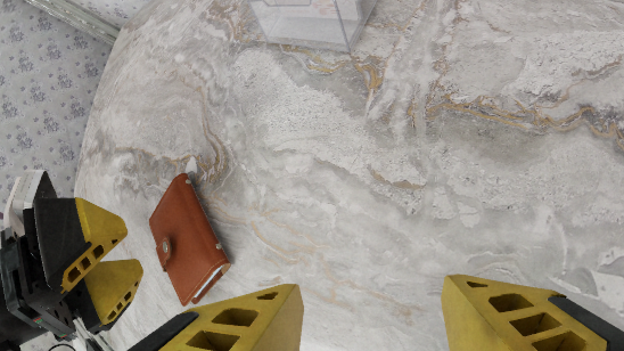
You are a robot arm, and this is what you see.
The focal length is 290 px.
Which is the shorter reach from the fingertips, the spot at pixel (548, 244) or the spot at pixel (292, 49)?
Answer:
spot at pixel (548, 244)
Estimate how far the brown card holder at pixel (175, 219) sits to the left or right of the gripper tips. I need it in cm. Just the number. Use signs: + is left.
Answer:
17.0
